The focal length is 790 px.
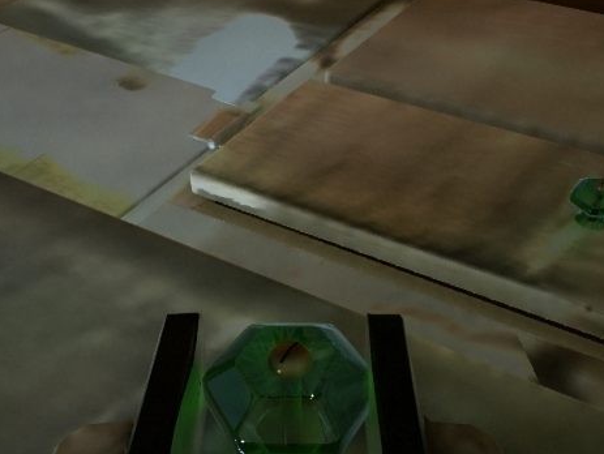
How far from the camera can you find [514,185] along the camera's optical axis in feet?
1.593

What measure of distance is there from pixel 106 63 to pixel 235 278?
20.50 inches

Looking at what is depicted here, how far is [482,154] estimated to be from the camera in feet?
1.688

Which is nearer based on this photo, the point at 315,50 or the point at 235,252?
the point at 235,252

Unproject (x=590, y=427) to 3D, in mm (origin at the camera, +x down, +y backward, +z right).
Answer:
(40, -156, 57)

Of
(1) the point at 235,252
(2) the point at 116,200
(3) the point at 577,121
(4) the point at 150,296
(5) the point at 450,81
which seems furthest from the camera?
(5) the point at 450,81

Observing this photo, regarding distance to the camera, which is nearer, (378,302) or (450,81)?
(378,302)

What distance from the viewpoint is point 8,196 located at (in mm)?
220

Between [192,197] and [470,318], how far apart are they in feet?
0.682

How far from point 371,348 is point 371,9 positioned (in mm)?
672

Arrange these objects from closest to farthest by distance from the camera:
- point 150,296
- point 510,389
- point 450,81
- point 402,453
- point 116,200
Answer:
point 402,453, point 510,389, point 150,296, point 116,200, point 450,81

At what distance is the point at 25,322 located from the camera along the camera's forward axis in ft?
0.591

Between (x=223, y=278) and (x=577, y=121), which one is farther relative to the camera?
(x=577, y=121)

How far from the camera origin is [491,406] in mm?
160

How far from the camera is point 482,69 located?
2.051ft

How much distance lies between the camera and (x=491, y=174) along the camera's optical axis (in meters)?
0.496

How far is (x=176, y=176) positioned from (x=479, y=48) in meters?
0.285

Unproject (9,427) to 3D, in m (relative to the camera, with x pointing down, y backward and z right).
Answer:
(0.040, -0.157, -0.058)

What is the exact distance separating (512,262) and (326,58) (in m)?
0.321

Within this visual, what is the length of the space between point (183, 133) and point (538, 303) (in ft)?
0.951

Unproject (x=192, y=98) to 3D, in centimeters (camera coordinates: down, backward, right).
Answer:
(-10.1, -62.1, -8.6)

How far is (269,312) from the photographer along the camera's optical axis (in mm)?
182

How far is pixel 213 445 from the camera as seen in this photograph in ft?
0.502
